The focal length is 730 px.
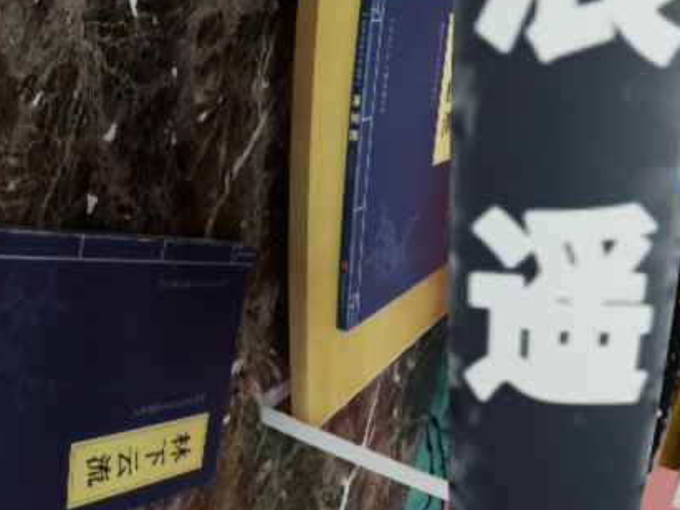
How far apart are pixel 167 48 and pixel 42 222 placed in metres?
0.09

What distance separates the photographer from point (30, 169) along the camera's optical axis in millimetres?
254

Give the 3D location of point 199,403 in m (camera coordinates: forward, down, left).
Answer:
(0.359, 0.073, 0.072)

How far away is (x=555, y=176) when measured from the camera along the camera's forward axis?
0.03m

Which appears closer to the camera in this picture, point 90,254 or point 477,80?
point 477,80

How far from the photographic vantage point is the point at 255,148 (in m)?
0.36

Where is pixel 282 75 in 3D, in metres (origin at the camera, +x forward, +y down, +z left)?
(0.366, -0.091, 0.031)

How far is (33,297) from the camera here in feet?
0.85

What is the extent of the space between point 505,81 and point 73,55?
0.845 feet

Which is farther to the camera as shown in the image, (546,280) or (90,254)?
(90,254)

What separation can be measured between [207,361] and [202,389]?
0.01 m

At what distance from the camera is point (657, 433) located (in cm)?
30.8

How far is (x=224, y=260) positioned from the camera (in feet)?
1.16

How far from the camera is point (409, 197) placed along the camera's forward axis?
1.391 ft

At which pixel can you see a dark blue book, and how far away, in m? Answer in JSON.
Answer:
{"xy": [15, 353], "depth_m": 0.255}

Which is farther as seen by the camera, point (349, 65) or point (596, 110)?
point (349, 65)

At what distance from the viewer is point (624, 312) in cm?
3.4
